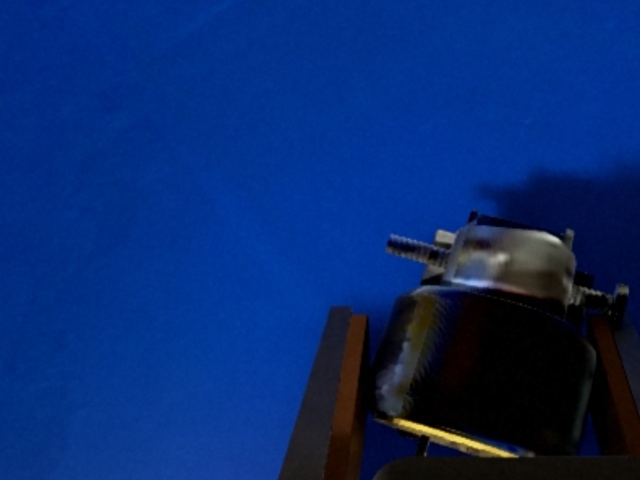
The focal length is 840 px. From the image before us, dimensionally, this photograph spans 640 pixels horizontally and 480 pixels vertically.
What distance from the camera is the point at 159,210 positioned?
0.745 feet

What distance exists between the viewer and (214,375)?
0.21 metres

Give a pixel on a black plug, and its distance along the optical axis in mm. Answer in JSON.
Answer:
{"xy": [496, 318], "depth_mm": 128}

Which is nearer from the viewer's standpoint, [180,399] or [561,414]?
[561,414]

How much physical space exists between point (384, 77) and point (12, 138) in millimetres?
102

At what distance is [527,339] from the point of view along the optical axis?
12.8 cm

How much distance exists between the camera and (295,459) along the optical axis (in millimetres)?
119

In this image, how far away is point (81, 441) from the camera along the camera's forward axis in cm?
21.4

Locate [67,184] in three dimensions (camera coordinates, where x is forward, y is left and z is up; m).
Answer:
(0.233, 0.066, 0.015)

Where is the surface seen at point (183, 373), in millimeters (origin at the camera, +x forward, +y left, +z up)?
(215, 32, -32)

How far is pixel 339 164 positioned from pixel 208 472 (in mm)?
81

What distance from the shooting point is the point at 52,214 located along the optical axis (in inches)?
9.08

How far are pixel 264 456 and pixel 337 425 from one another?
86 millimetres

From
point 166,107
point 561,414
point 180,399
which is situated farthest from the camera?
point 166,107

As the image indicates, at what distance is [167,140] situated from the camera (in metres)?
0.23

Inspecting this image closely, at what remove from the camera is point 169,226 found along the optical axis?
0.740ft

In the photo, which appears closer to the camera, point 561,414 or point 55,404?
point 561,414

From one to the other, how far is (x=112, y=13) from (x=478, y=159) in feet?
0.37
